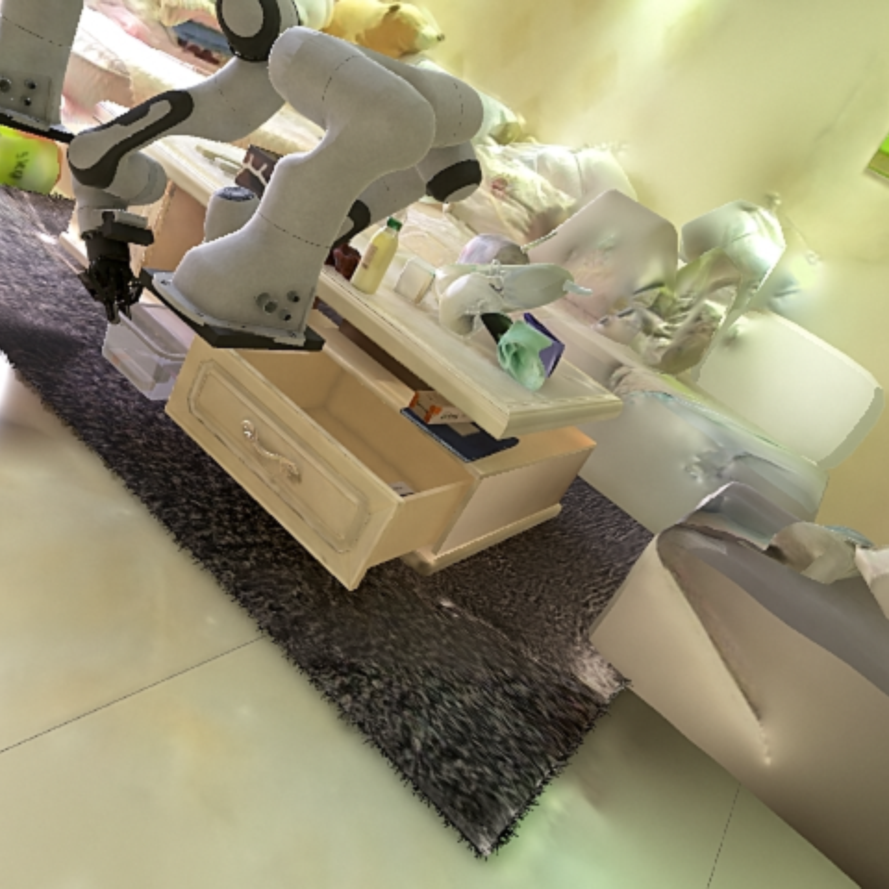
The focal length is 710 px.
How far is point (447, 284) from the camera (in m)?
1.595
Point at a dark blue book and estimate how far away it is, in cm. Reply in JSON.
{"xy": [469, 439], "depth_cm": 146.3}
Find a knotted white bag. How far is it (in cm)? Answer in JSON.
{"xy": [469, 304], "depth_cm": 155.9}
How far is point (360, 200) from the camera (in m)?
1.308
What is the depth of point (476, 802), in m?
1.073
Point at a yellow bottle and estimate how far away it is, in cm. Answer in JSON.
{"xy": [382, 245], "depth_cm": 144.1}
